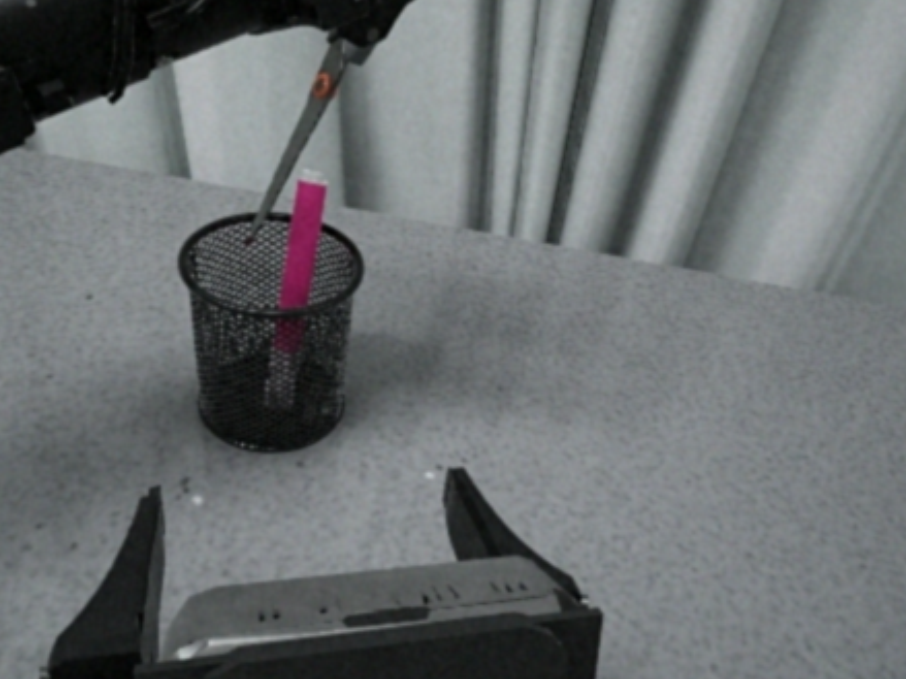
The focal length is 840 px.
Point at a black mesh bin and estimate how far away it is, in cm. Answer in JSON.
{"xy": [316, 419], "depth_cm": 45.8}
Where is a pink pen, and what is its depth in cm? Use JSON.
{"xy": [308, 184], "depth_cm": 43.3}
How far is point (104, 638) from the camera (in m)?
0.221
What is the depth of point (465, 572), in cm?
18.3
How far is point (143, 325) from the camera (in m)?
0.526
